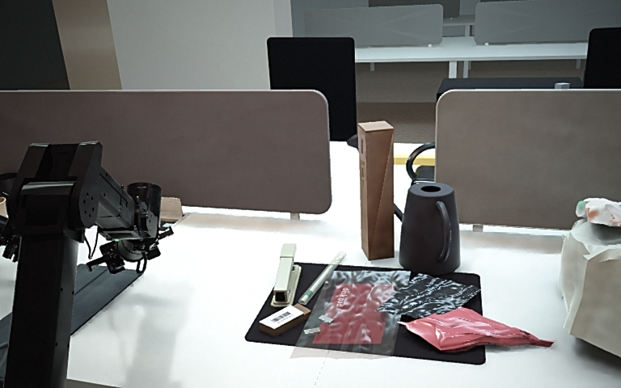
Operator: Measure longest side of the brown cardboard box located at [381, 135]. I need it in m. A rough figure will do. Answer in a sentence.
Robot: Based on the photo, the length of the brown cardboard box located at [381, 135] is estimated at 0.29 metres.
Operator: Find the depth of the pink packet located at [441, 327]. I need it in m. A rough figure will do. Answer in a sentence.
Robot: In camera coordinates, the pink packet located at [441, 327] has a depth of 0.93 metres.
